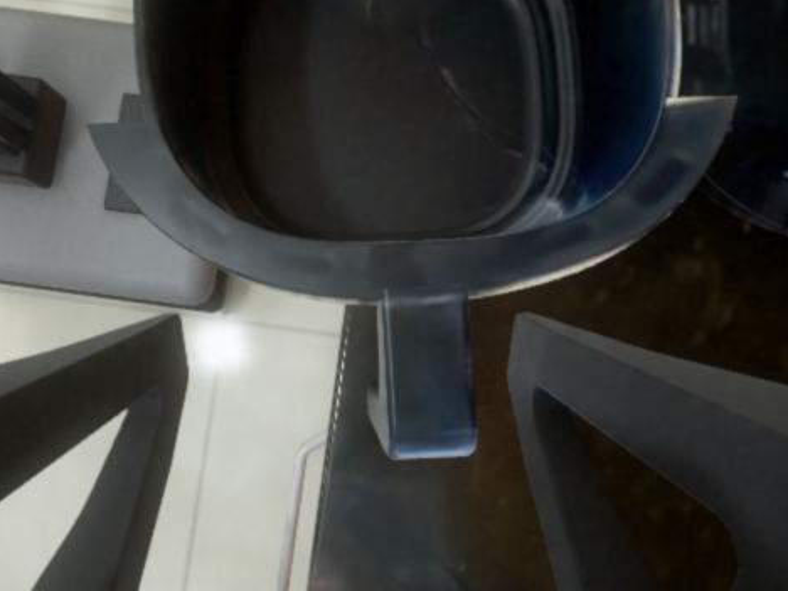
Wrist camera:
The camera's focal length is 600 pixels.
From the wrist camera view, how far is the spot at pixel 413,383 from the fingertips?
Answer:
Approximately 7.6 centimeters.
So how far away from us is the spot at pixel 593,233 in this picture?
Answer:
Its depth is about 18.8 centimeters.
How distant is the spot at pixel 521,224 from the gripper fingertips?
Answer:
I estimate 17.7 centimeters.
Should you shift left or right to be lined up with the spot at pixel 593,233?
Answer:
Looks like right.
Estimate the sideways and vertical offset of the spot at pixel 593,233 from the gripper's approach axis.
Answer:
The gripper should go 7.7 centimeters right and 1.1 centimeters down.
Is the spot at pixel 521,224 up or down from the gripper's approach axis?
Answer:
The gripper should go down.
